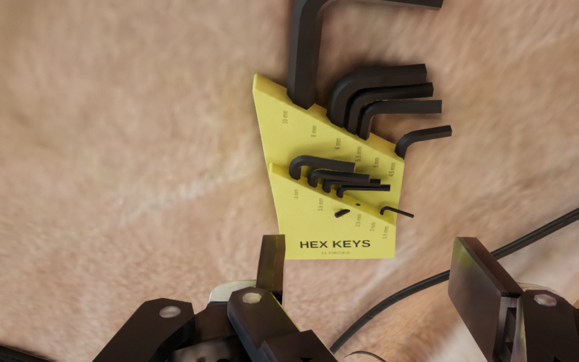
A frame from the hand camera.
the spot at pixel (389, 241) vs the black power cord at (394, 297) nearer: The spot at pixel (389, 241)
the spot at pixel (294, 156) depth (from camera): 7.1 inches
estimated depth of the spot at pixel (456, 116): 7.2 inches
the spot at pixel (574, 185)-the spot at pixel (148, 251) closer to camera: The spot at pixel (574, 185)
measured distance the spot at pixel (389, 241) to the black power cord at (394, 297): 1.8 inches
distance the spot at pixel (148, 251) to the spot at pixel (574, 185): 7.2 inches
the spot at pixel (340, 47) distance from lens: 6.5 inches
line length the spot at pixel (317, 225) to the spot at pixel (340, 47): 2.7 inches
